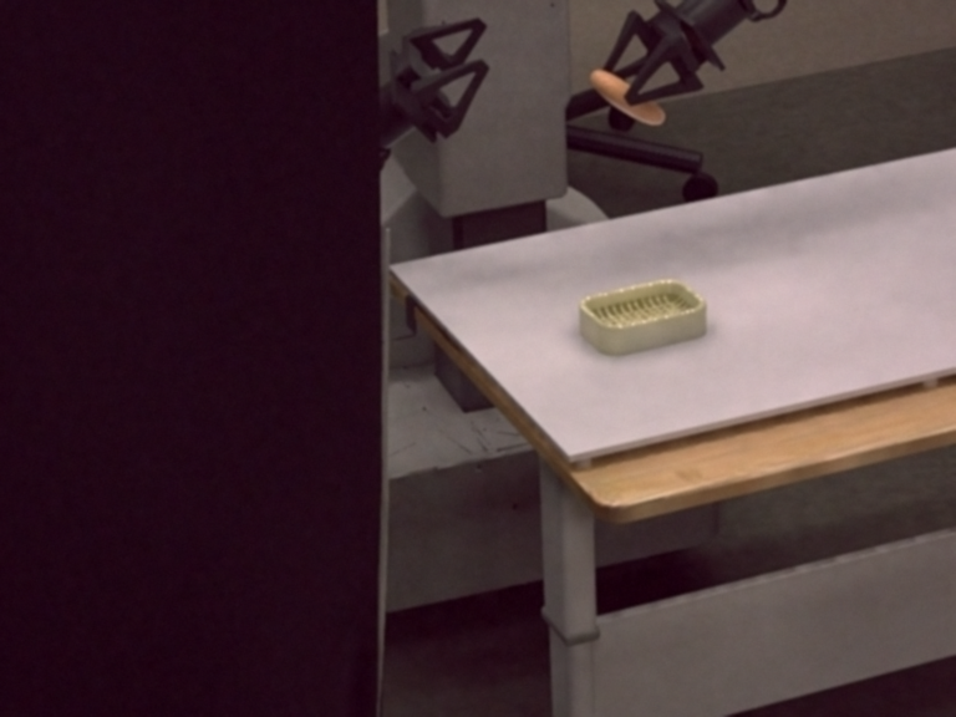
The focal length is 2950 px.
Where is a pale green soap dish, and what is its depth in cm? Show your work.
Location: (635, 323)
Opposite edges: (578, 332), (706, 303)
Apparent span = √((706 − 578)² + (332 − 303)²) = 131 px
Physical span ≈ 13.6 cm
Distance from the camera = focal length × physical span ÷ apparent span = 2950 × 13.6 ÷ 131 = 306.3 cm
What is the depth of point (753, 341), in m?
3.054
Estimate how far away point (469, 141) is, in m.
3.525
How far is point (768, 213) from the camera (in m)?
3.344
